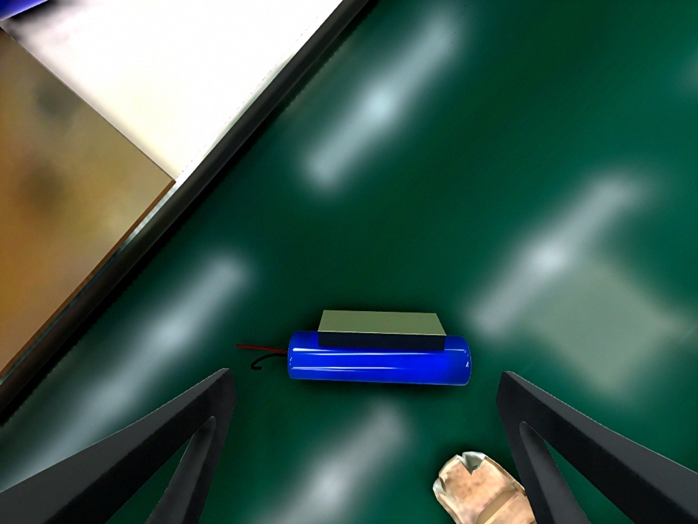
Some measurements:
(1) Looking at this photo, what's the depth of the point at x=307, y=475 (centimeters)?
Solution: 12.9
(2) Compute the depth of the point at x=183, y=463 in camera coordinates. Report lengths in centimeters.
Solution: 8.5
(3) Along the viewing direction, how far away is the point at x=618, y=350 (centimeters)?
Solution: 12.3
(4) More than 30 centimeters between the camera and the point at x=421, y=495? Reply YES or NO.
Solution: NO
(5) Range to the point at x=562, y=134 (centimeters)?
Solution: 12.4
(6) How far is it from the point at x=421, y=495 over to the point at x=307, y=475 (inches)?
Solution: 1.9
